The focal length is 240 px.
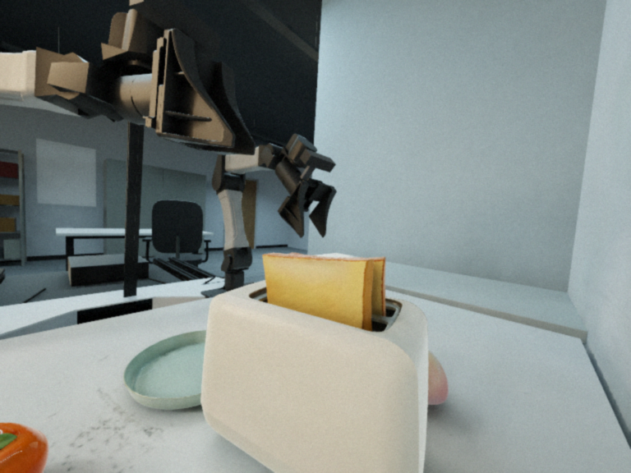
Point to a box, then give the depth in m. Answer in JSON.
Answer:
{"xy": [112, 264], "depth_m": 0.916}

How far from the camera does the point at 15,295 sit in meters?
0.737

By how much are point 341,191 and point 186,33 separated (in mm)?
1525

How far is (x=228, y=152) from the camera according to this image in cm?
27.8

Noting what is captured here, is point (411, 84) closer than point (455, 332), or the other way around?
point (455, 332)

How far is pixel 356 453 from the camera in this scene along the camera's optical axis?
17.2cm

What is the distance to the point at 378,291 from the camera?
0.229 meters

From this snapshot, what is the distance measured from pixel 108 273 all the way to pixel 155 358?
28.79 inches

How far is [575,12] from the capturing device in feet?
3.165

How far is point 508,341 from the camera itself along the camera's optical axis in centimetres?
54.5

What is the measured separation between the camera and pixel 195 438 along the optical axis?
26.5 cm

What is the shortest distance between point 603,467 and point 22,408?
2.191ft

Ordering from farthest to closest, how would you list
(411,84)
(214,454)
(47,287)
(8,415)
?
(411,84), (47,287), (8,415), (214,454)

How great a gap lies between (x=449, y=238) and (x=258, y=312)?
130.9 centimetres

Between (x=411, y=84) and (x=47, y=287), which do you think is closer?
(x=47, y=287)

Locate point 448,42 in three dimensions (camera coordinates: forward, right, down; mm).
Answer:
(1275, 704, -1031)

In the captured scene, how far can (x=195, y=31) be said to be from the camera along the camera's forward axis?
0.927 feet

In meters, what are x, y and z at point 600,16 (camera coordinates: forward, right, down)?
(0.922, 1.093, -0.847)
